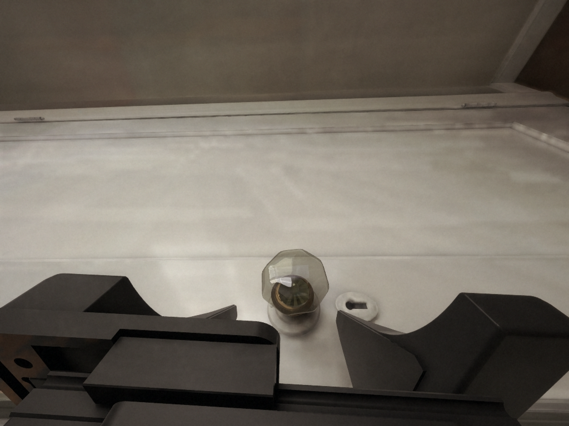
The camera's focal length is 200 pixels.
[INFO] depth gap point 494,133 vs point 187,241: 252mm
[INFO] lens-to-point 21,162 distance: 505mm
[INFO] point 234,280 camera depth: 227mm
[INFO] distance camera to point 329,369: 164mm
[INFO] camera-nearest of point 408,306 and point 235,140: point 408,306
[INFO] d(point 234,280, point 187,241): 111mm
